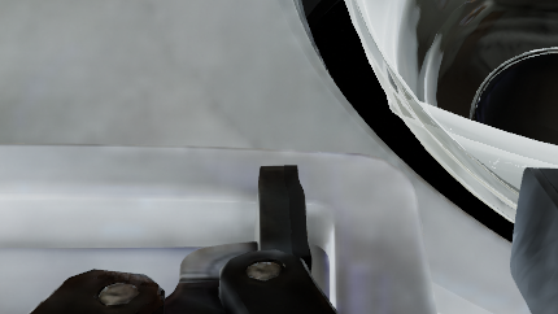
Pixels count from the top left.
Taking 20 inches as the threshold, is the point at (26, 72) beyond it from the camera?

No

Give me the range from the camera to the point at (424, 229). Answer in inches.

11.5

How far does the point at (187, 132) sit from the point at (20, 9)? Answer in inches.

3.5

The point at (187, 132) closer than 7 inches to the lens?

No

